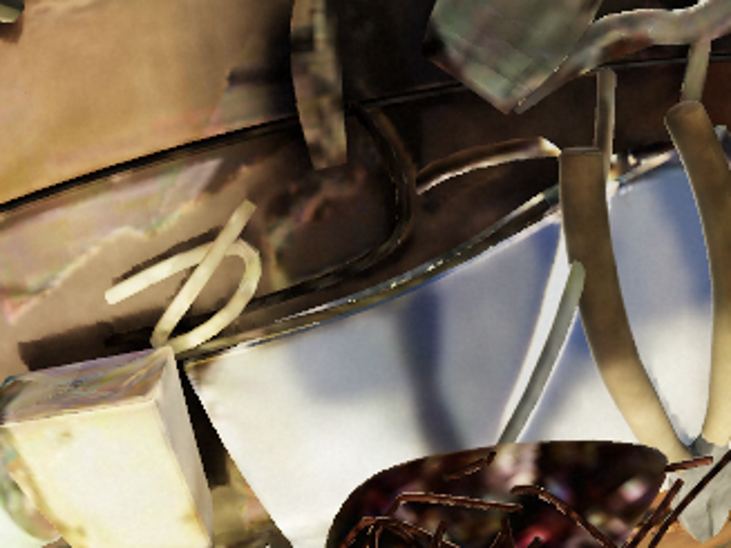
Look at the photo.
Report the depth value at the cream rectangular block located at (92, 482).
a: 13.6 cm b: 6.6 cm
a
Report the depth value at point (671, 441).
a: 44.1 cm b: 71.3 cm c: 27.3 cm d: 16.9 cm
d
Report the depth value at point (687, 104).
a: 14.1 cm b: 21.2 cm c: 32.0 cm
a
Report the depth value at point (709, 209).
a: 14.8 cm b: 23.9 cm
a
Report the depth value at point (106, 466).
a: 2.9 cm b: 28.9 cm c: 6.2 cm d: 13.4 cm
d
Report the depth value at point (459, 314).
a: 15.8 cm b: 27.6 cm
a
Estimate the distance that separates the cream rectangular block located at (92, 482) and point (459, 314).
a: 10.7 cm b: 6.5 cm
a
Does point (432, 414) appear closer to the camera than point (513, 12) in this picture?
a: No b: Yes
a
